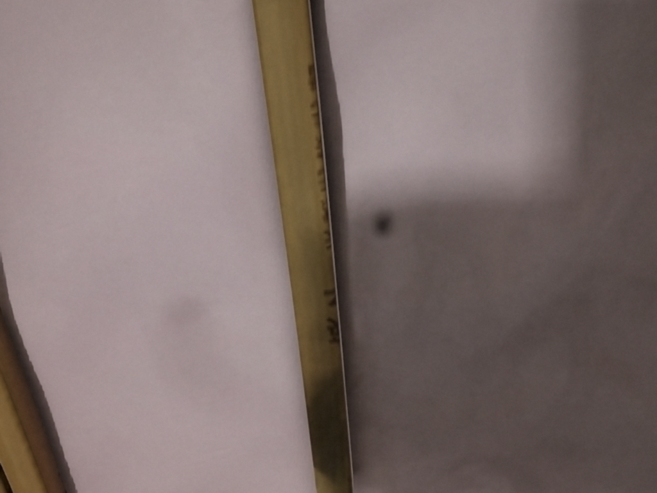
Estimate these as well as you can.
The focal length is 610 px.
<question>Work out how far the long thin wooden stick at (314, 300) is from the camera's viewpoint. Use a full sentence.</question>
<answer>From where the picture was taken, the long thin wooden stick at (314, 300) is about 96mm away.</answer>
<question>Find the distance between the spot at (499, 325) and the camera. Tell me briefly.</question>
<answer>Measured from the camera, the spot at (499, 325) is 104mm away.</answer>
<question>What's the camera's distance to the spot at (410, 274)? Use a full sentence.</question>
<answer>Seen from the camera, the spot at (410, 274) lies at a depth of 99mm.</answer>
<question>If you stretched a string from the long thin wooden stick at (314, 300) straight to the spot at (507, 199), how long would it be? Use a full sentence.</question>
<answer>The vector from the long thin wooden stick at (314, 300) to the spot at (507, 199) has a length of 34mm.</answer>
<question>Is the spot at (27, 19) farther from the camera than the spot at (489, 339), or is it the other way around? Use a full sentence.</question>
<answer>Out of the spot at (27, 19) and the spot at (489, 339), the one further from the camera is the spot at (489, 339).</answer>
<question>What distance separates the spot at (110, 88) from the camera? Use a full sentence.</question>
<answer>From the viewpoint of this photo, the spot at (110, 88) is 88mm away.</answer>
<question>From the camera's point of view, is the spot at (650, 36) more than 150mm away? (Y/N)</question>
<answer>N.</answer>
